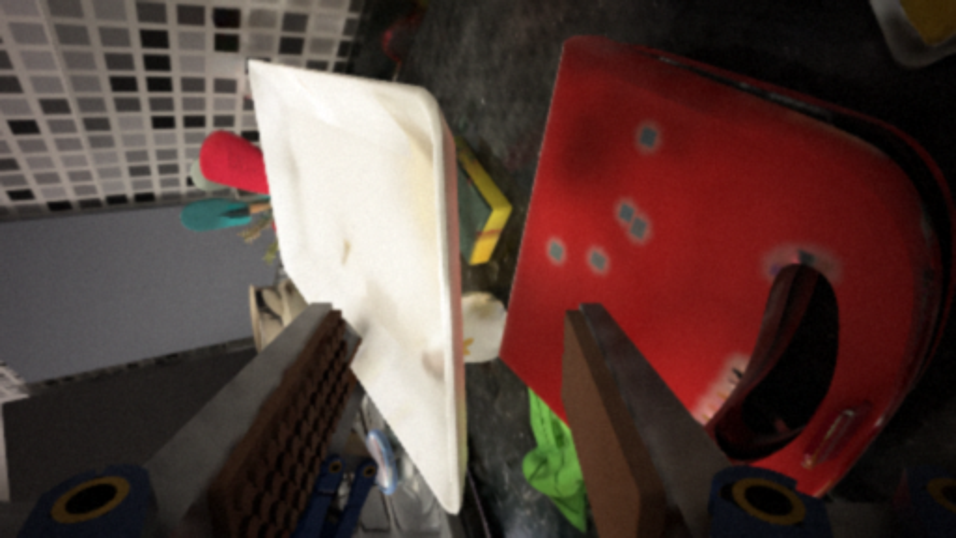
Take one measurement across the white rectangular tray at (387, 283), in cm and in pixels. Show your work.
Physical size ≈ 13.5 cm
Edge pixels: (345, 74), (414, 464)
Size in pixels = √((414 − 345)² + (464 − 74)²) = 396 px
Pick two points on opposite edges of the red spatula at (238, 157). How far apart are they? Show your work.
Physical size ≈ 5.5 cm
Edge pixels: (231, 186), (243, 138)
Size in pixels = √((243 − 231)² + (186 − 138)²) = 49 px
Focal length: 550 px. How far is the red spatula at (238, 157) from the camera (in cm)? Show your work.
Depth = focal length × physical size / size in pixels = 550 × 5.5 / 49 = 61.7 cm
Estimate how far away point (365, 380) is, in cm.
23.8
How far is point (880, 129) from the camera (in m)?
0.205
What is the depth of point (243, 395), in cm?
7.6
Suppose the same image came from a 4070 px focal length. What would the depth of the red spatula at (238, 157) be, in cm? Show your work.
Depth = focal length × physical size / size in pixels = 4070 × 5.5 / 49 = 456.8 cm
